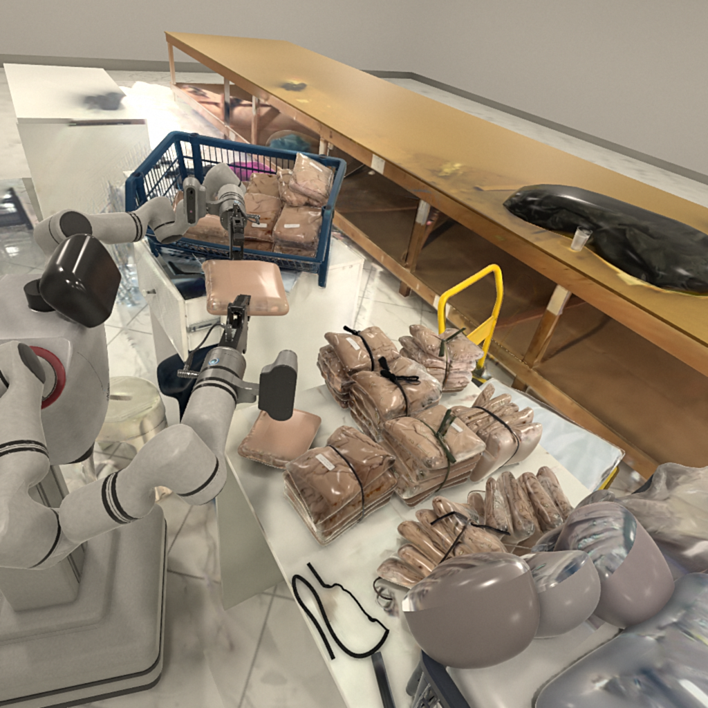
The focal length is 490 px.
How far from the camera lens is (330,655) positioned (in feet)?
2.54

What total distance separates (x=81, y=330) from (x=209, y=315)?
2.036 feet

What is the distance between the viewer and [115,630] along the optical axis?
132.7 centimetres

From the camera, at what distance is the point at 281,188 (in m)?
1.45

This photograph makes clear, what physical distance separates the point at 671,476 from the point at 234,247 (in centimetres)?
114.8

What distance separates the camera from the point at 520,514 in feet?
2.85

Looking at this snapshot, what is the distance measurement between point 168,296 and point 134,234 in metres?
0.33

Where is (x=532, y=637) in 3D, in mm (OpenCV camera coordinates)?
(179, 284, 490)

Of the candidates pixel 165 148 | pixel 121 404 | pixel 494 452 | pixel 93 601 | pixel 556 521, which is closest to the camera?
pixel 556 521

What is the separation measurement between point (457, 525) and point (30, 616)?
3.962ft

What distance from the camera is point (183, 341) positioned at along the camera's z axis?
144.6 centimetres

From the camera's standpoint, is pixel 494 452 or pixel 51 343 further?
pixel 494 452

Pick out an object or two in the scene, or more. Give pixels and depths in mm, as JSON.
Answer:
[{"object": "blue crate", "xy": [135, 180], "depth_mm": 1354}]

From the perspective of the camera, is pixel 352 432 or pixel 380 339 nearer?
pixel 352 432

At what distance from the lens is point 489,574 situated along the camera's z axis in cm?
49.6

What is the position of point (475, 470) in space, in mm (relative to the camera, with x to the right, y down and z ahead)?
(264, 253, 1061)

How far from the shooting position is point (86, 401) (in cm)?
90.8

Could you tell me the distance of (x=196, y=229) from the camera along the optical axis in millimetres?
1431
